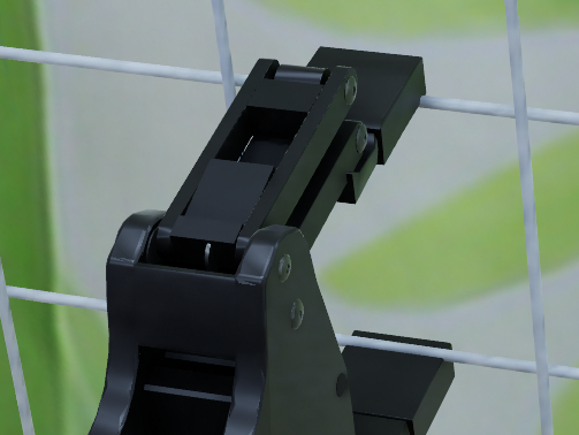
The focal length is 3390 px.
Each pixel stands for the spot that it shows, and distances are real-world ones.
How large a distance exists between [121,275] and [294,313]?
2.6 cm

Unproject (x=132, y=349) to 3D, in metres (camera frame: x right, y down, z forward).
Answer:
(-0.022, 0.019, 0.487)

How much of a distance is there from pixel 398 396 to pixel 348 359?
1.4 centimetres

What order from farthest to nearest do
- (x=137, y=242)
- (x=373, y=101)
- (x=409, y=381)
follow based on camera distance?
(x=409, y=381) → (x=373, y=101) → (x=137, y=242)

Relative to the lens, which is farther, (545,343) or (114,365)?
(545,343)

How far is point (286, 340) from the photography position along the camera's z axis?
48.6 centimetres

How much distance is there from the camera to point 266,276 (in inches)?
18.76

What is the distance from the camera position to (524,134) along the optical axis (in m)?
0.536

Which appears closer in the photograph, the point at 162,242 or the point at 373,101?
the point at 162,242

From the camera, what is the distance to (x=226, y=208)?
0.490m

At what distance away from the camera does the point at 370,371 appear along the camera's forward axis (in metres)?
0.568

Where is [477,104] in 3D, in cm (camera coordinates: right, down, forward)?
(3.0, -1.8, 53.9)

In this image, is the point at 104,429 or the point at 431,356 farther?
the point at 431,356

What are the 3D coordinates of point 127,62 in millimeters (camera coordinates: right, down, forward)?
(-27, -26, 560)

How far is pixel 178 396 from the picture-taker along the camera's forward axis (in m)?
0.489

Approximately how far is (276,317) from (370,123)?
54mm

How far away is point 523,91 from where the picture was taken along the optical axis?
532 millimetres

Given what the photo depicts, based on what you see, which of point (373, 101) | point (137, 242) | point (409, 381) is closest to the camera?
point (137, 242)

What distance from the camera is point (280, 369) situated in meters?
0.486

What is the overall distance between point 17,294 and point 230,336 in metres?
0.122

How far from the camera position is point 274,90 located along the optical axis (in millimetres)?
511
